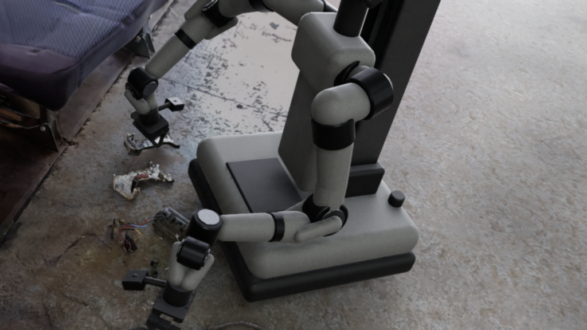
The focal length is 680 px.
direct distance the silver housing at 129,144–the spot at 269,167: 1.5 ft
the silver housing at 129,144 camera depth: 6.5 ft
far object the spot at 371,253 vs the spot at 449,81: The spot at 449,81
the spot at 475,123 depth (from camera): 8.5 ft
further back: the spot at 457,314 or the spot at 46,291: The spot at 457,314
the spot at 269,167 depth value: 5.8 ft
the spot at 122,244–the spot at 475,123 distance: 4.8 ft
true distance the spot at 449,81 to the spot at 457,314: 4.1 ft
